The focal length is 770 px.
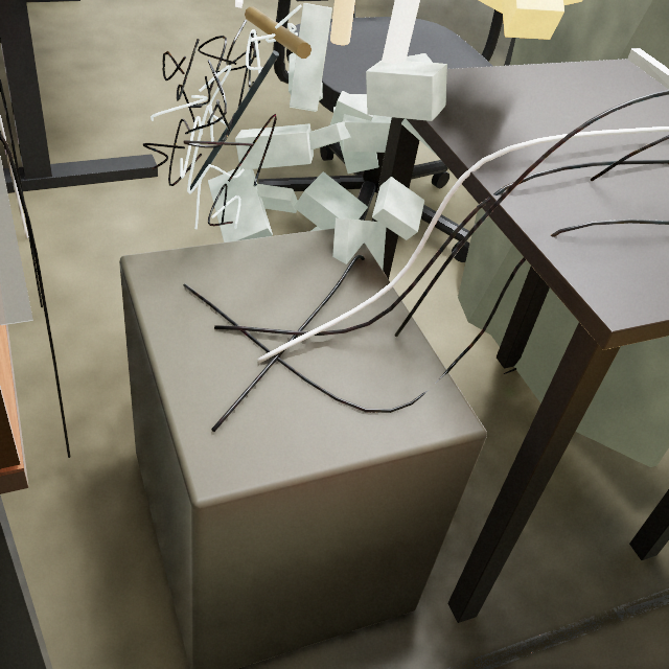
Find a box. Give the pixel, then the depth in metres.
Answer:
[299, 510], 0.970 metres

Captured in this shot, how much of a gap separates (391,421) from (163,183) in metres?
1.445

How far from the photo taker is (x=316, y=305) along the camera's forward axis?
3.795 feet

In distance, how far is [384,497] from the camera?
40.41 inches

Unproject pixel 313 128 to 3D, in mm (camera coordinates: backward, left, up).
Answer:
(-2559, 71, 688)

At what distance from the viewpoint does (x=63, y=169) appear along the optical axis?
7.035ft

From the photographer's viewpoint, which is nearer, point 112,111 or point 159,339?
point 159,339

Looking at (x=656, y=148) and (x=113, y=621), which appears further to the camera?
(x=113, y=621)

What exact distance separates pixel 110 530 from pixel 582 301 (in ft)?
3.139

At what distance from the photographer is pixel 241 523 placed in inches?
37.02

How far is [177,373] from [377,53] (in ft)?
3.896

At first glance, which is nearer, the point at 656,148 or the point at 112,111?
the point at 656,148

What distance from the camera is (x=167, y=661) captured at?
4.079 ft

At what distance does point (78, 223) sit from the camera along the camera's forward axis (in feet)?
6.682

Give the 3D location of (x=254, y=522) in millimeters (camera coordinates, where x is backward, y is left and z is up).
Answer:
(-949, 99, -232)

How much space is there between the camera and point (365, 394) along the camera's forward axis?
1.038m

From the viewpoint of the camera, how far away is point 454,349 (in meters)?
1.862

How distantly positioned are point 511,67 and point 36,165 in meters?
1.351
